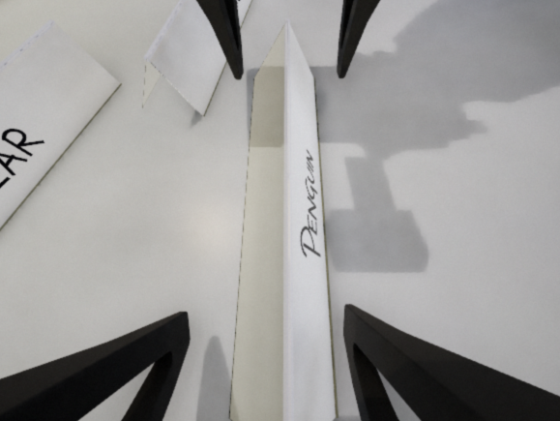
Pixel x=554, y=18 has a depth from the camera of 199 mm.
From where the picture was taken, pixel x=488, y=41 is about 191 mm away.
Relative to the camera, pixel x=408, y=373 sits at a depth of 48 mm.
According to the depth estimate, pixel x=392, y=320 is 116 mm from the camera.
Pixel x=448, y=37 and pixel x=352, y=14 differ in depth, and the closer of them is pixel x=352, y=14.
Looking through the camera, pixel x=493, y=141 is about 153 mm away.
